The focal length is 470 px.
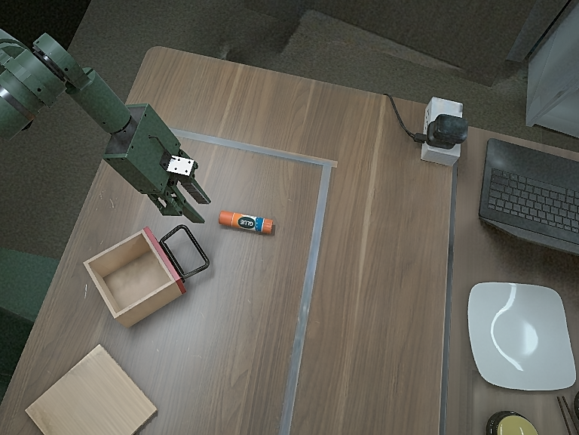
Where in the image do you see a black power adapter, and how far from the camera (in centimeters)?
(453, 124), 95.8 centimeters

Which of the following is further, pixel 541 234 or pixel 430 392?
pixel 541 234

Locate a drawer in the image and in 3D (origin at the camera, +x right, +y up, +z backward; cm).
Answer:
(120, 278), at (-31.5, -11.3, -87.7)

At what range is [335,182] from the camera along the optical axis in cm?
99.8

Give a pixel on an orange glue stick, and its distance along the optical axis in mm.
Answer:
(261, 224), 917 mm

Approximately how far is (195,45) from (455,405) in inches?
75.69

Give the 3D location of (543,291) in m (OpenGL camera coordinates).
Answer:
(0.524, -0.152, -0.972)

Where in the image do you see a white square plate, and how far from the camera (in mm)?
[506, 338], 942 mm

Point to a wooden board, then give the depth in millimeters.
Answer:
[95,410], 776 millimeters

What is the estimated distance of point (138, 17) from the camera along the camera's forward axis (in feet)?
7.411

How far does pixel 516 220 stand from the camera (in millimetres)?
1045

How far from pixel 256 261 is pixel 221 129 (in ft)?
1.020

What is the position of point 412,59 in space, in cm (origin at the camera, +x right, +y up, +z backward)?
(59.1, 76.2, -227.4)

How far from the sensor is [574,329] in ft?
3.173

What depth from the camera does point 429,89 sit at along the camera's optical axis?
223.1 cm

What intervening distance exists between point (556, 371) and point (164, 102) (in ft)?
3.206

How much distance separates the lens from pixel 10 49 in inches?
22.18

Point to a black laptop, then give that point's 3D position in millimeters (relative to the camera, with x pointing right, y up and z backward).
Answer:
(549,211), at (587, 14, -1062)

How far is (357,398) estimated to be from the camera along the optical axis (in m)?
0.830

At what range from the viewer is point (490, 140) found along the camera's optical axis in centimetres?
112.5

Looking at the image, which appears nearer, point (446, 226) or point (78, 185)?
point (446, 226)

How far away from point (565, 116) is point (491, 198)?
4.351 ft

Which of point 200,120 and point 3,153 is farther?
point 3,153
